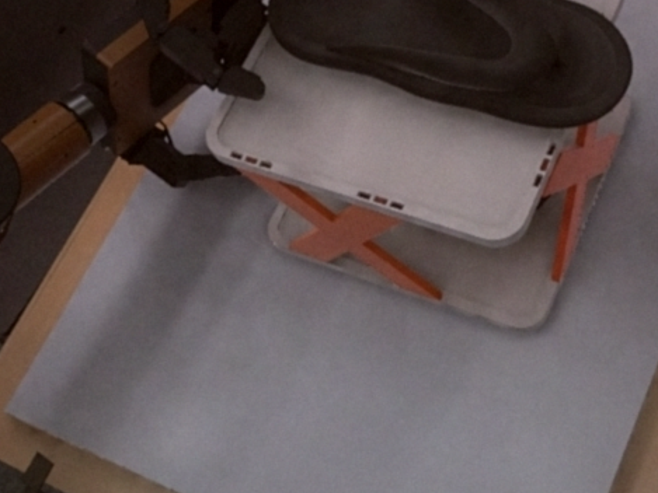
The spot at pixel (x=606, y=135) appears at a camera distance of 953 millimeters.
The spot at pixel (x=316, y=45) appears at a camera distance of 857 millimeters.
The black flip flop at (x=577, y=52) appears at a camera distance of 808 millimeters.
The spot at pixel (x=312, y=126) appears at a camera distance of 860 millimeters.
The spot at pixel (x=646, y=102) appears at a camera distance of 992 millimeters.
